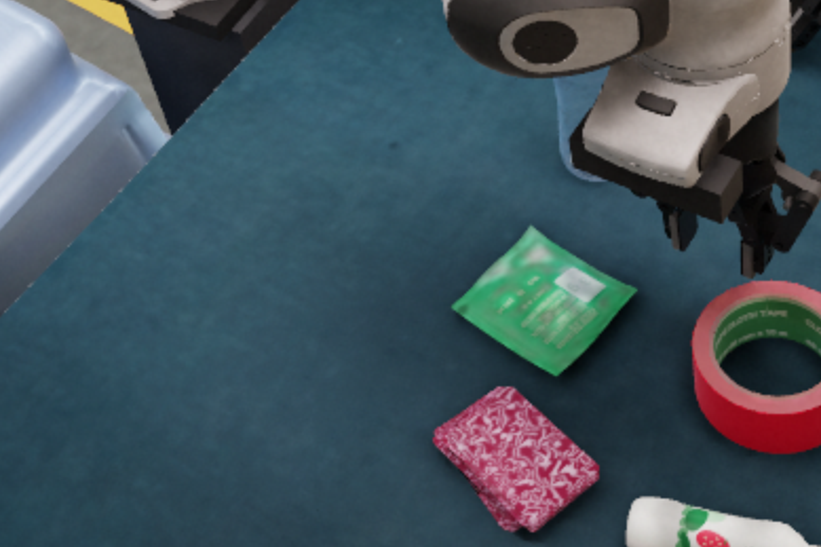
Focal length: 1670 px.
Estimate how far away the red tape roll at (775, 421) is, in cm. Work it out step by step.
Actual size ~ 10.9 cm
Edges: (775, 280), (775, 453)
Apparent size = 453 - 280 = 173 px
Distance = focal length * actual size / apparent size = 1670 * 10.9 / 173 = 105.2 cm
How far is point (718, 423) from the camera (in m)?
1.058
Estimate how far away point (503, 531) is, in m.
1.048
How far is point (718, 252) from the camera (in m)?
1.163
